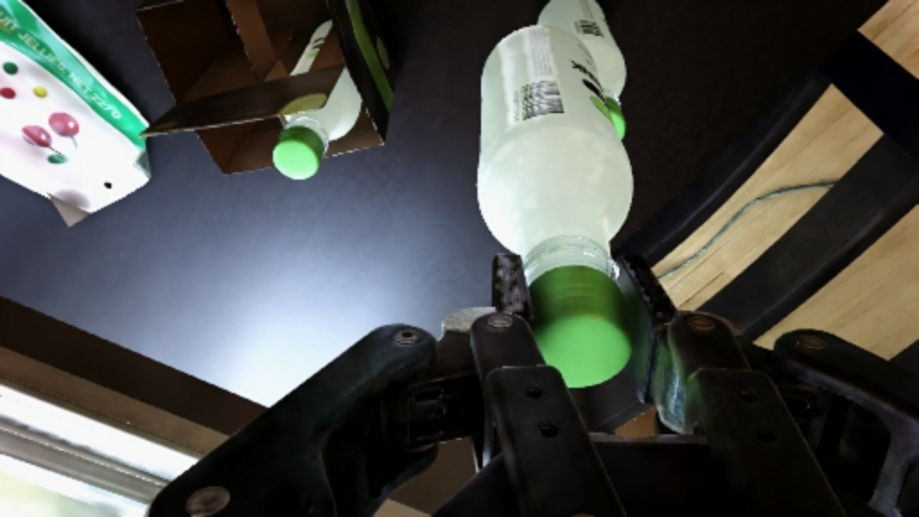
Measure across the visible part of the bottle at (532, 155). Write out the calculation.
Actual size ≈ 4.5 cm
Opposite edges: (479, 155), (627, 155)
Apparent size = 627 − 479 = 148 px
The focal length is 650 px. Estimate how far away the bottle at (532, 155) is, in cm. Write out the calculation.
Distance from the camera = focal length × actual size / apparent size = 650 × 4.5 / 148 = 19.8 cm
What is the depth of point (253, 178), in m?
0.565
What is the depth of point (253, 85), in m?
0.392
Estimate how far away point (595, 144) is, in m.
0.188
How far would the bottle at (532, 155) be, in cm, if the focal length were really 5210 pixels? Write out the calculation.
Distance from the camera = focal length × actual size / apparent size = 5210 × 4.5 / 148 = 158.4 cm
